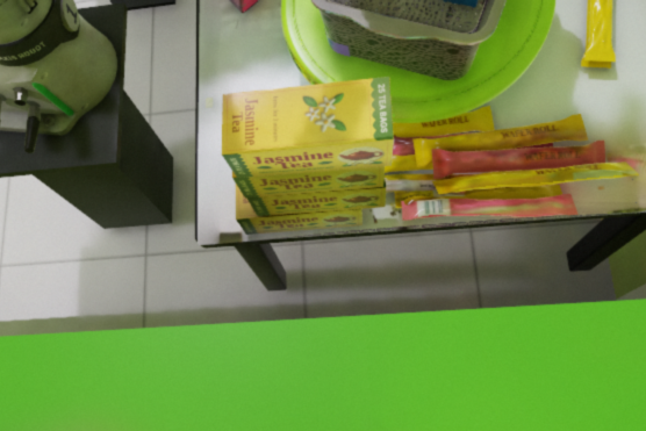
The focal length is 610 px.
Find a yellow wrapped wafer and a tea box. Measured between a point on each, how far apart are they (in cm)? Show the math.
Yellow wrapped wafer: at (494, 178), depth ≈ 65.2 cm
Tea box: at (325, 199), depth ≈ 62.3 cm
Gap across the image ≈ 18.5 cm
Depth gap = 65.2 - 62.3 = 2.9 cm
Distance = √(gap across the image² + depth gap²) = √(18.5² + 2.9²) = 18.7 cm
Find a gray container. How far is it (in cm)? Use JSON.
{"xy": [359, 15], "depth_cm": 59.1}
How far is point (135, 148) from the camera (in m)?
0.982
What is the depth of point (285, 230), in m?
0.722
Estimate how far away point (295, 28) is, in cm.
72.3
